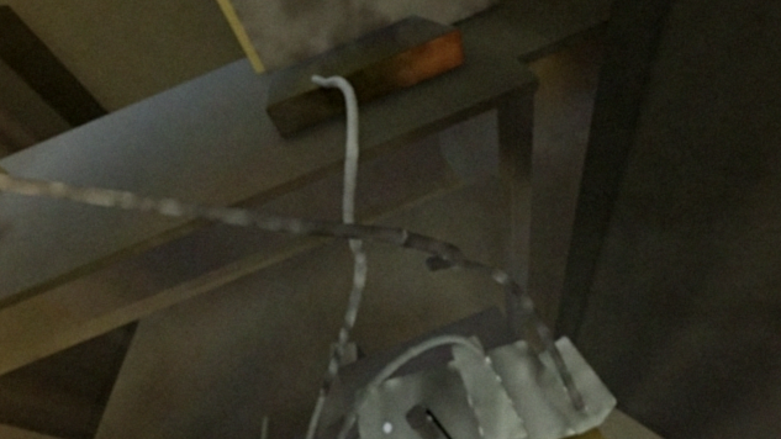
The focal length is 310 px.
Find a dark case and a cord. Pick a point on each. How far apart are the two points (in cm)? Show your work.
Dark case: at (409, 41), depth ~ 34.5 cm
Cord: at (450, 253), depth ~ 11.4 cm
Offset across the image ~ 21.6 cm
Depth offset = 34.5 - 11.4 = 23.1 cm
Total distance = sqrt(offset across the image**2 + depth offset**2) = sqrt(21.6**2 + 23.1**2) = 31.6 cm
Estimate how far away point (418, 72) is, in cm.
34.1
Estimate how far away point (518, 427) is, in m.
0.237
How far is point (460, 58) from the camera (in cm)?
34.3
